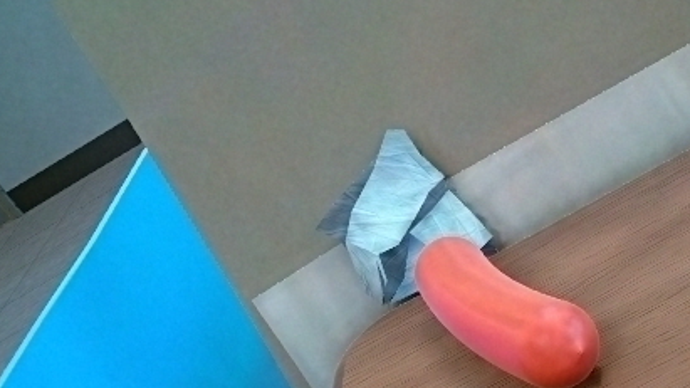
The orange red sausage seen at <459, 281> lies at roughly 41.5 centimeters from the camera.
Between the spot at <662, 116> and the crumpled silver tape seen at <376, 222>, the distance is 11.4 centimeters.
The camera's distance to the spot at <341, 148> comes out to 49.1 centimeters.
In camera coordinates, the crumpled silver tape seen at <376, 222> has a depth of 49.0 centimeters.
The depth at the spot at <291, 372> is 51.9 centimeters.
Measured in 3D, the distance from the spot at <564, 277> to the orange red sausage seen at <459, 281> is 4.2 centimeters.
